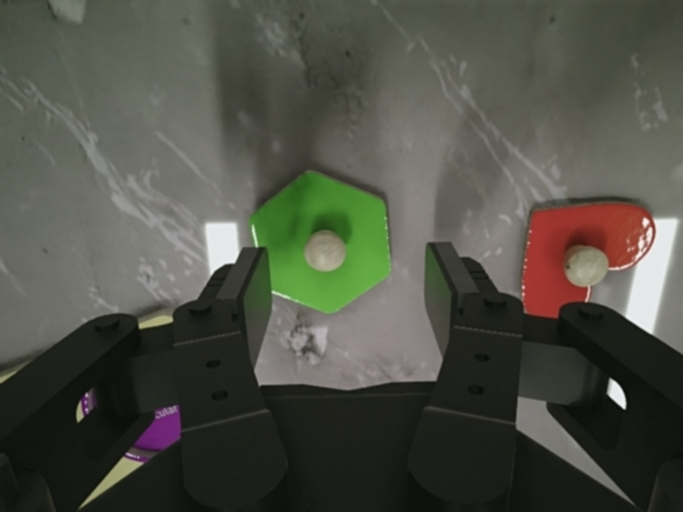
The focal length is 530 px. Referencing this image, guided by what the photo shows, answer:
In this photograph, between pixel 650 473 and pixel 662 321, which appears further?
pixel 662 321

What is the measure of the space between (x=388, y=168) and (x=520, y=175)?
4.2cm

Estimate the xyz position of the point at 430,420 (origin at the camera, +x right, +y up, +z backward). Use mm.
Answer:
(12, -22, -69)

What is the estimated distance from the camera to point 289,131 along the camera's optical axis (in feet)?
0.537

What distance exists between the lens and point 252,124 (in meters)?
0.163

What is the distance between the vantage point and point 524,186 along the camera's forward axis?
0.557 feet

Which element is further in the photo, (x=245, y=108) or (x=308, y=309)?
(x=308, y=309)

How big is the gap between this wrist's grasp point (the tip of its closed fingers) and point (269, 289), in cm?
2.4

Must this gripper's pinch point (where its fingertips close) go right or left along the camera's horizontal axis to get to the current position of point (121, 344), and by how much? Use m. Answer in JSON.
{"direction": "left", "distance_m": 0.046}

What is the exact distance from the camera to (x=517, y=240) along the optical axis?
17.7 centimetres

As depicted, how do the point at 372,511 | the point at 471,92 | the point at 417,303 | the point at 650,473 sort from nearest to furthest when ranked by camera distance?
the point at 372,511
the point at 650,473
the point at 471,92
the point at 417,303

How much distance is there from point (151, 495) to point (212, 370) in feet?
0.069

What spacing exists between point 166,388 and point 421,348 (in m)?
0.104

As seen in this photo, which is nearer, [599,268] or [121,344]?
[121,344]

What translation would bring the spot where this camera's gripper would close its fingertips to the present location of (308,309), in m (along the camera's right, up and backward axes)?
(-0.014, -0.012, -0.030)

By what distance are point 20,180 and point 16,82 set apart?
3.1 centimetres

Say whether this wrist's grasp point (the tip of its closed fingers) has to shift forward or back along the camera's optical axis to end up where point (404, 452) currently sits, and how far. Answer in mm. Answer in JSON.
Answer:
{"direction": "back", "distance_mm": 81}

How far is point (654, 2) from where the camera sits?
15.0cm

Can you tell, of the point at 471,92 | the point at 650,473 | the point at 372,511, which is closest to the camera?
the point at 372,511

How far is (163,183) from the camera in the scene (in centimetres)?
17.0

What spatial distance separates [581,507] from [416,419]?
2.5cm

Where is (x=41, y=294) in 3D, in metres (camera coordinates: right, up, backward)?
(-0.105, -0.014, -0.185)

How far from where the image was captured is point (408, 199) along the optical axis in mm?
172

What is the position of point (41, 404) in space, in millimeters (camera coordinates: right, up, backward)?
(-49, -24, -87)

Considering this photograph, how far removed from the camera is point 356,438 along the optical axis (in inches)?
3.09

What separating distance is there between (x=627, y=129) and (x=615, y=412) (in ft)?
0.311

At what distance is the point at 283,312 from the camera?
0.187 metres
